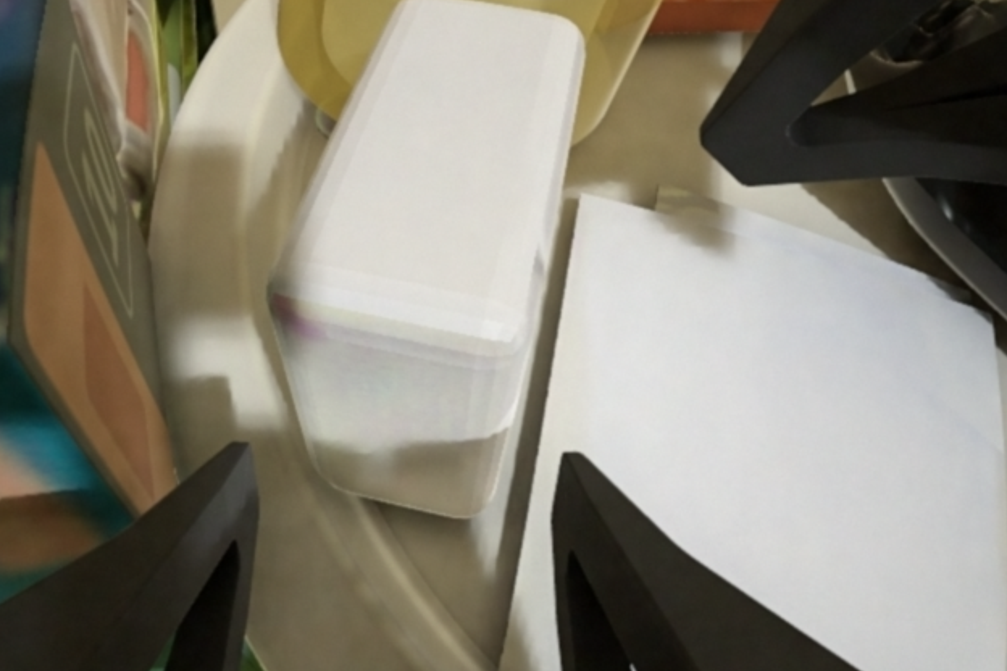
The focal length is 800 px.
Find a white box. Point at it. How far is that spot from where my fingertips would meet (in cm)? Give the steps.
Where the fingertips would meet: at (405, 479), depth ≈ 11.8 cm
White box: at (417, 210), depth ≈ 11.3 cm
Forward = object depth - fingertip depth = 11.3 - 11.8 = -0.5 cm
Right of the fingertips ≈ 0.2 cm
Down from the fingertips ≈ -3.9 cm
Distance = √(forward² + right² + down²) = √((-0.5)² + 0.2² + (-3.9)²) = 3.9 cm
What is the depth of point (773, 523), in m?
0.16
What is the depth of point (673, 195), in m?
0.21
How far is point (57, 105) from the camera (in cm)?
10.5
